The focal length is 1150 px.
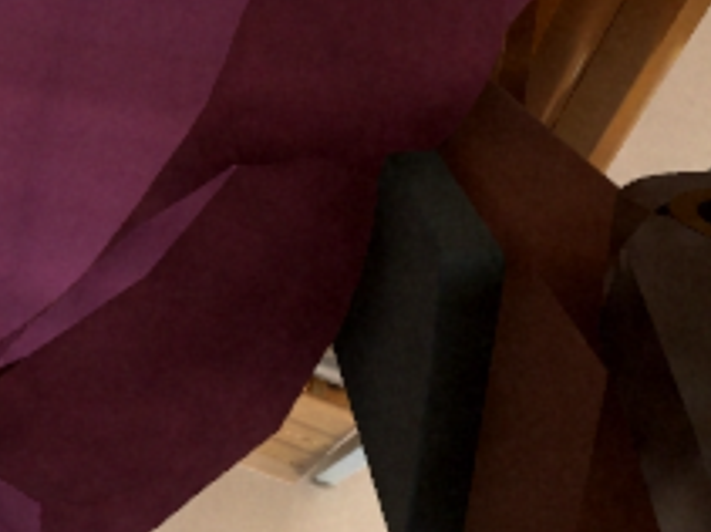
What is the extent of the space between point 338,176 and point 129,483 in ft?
0.087

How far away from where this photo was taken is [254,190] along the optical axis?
67 millimetres

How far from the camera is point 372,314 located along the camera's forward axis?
0.073m

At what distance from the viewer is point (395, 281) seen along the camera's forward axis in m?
0.067

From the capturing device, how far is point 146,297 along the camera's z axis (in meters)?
0.067

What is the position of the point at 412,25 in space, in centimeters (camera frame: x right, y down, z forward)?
(0.3, -1.3, 6.5)

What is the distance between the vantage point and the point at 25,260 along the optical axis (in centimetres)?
6.3

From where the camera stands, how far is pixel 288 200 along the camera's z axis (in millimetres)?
69

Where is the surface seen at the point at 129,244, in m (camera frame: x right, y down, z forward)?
(-0.013, -0.001, 0.065)

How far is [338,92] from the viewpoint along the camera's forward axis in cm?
6.5

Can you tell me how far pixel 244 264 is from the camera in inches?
2.71

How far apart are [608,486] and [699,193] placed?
0.012m

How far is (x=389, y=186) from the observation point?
2.69 inches

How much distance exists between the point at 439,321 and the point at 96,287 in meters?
0.020

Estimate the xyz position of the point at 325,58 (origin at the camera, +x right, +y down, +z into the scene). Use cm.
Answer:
(-0.2, -1.2, 6.5)
